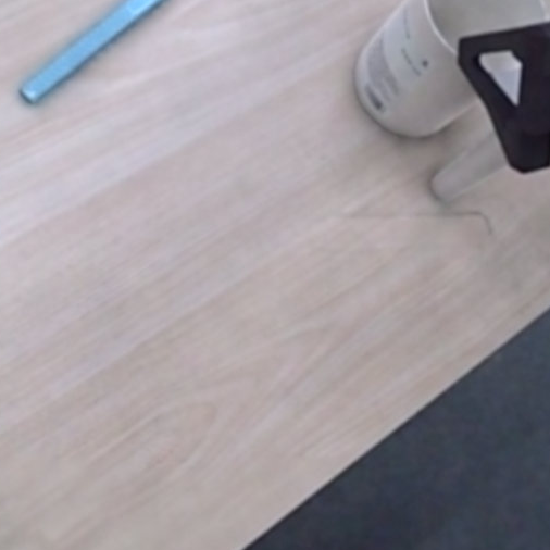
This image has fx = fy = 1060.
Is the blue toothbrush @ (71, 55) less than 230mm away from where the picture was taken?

no

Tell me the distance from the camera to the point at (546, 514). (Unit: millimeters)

1316mm

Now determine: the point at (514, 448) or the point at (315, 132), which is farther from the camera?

the point at (514, 448)

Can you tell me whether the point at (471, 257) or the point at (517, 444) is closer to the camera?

the point at (471, 257)

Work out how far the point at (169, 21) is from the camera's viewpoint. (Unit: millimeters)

602mm

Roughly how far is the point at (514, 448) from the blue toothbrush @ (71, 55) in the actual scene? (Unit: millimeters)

917mm

